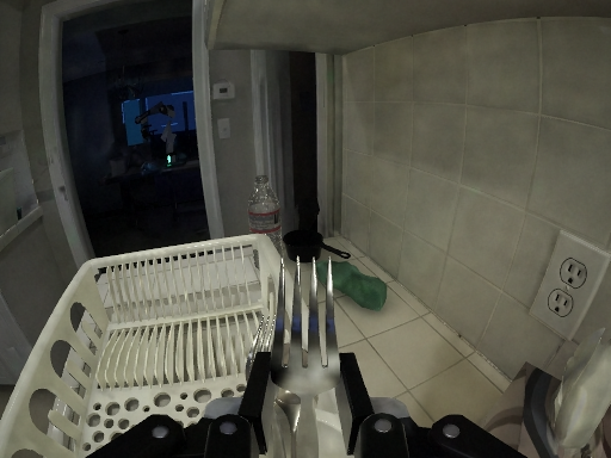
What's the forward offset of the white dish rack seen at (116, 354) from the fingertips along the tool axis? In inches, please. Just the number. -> 7.5
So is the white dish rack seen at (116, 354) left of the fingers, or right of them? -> left
